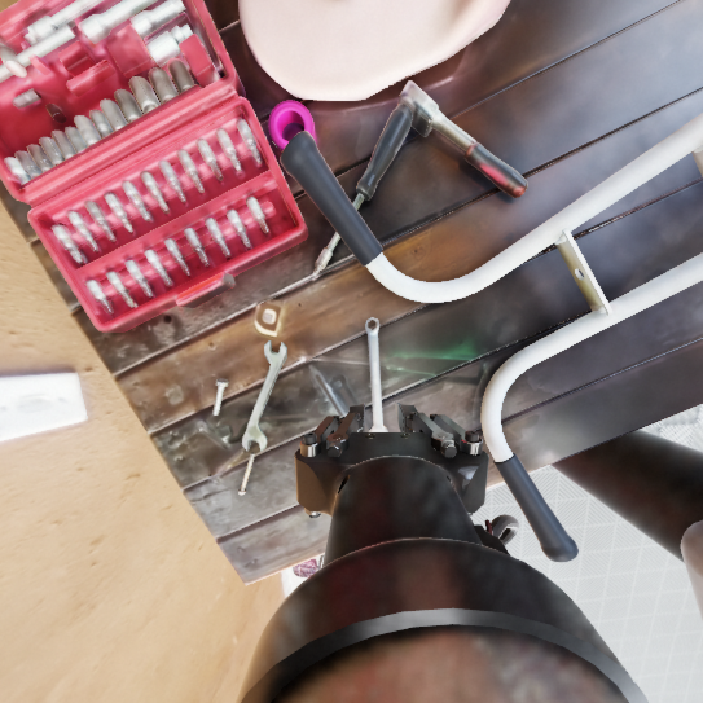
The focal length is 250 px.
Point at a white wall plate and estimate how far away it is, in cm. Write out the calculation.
Pixel: (23, 411)
Edge pixels: (14, 376), (28, 434)
Size in pixels = √((28 − 14)² + (434 − 376)²) = 60 px
True size ≈ 8.1 cm
Depth = focal length × true size / size in pixels = 250 × 8.1 / 60 = 33.8 cm
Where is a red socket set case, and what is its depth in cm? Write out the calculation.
Pixel: (223, 101)
Edge pixels: (28, 204), (237, 73)
Size in pixels = √((237 − 28)² + (204 − 73)²) = 247 px
True size ≈ 23.3 cm
Depth = focal length × true size / size in pixels = 250 × 23.3 / 247 = 23.6 cm
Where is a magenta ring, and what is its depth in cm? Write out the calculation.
Pixel: (295, 111)
Edge pixels: (269, 132), (310, 113)
Size in pixels = √((310 − 269)² + (132 − 113)²) = 45 px
True size ≈ 4.2 cm
Depth = focal length × true size / size in pixels = 250 × 4.2 / 45 = 23.3 cm
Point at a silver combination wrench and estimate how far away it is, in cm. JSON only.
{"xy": [377, 400], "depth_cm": 29.0}
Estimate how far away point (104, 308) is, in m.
0.259
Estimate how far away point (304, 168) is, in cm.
19.8
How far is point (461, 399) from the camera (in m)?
0.295
